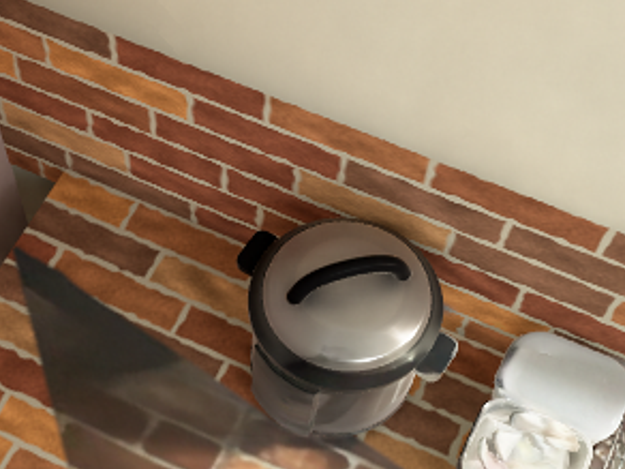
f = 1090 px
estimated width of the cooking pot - 0.25 m
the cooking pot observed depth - 1.41 m
